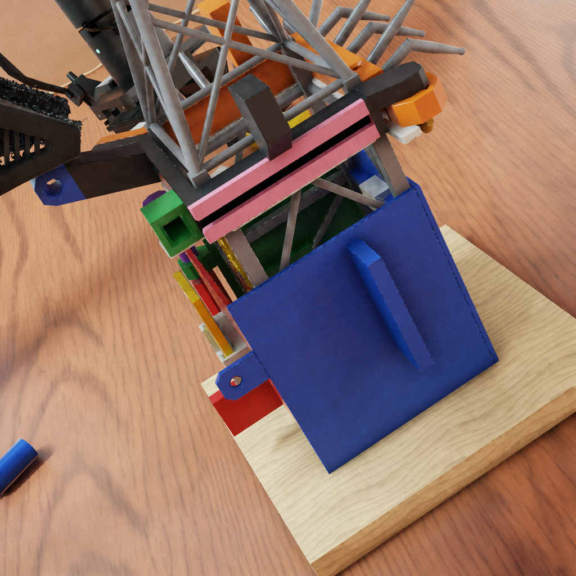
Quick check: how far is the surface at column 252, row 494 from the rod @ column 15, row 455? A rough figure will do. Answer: around 0.20 metres
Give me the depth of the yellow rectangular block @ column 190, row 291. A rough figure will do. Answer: around 0.56 metres
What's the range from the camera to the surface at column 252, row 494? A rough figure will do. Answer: around 0.62 metres
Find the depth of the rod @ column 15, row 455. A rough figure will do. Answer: around 0.73 metres
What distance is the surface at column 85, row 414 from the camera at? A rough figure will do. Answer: around 0.76 metres
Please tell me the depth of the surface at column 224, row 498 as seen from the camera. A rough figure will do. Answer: around 0.63 metres
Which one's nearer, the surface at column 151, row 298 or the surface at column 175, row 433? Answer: the surface at column 175, row 433
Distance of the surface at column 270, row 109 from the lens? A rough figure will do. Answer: around 0.46 metres
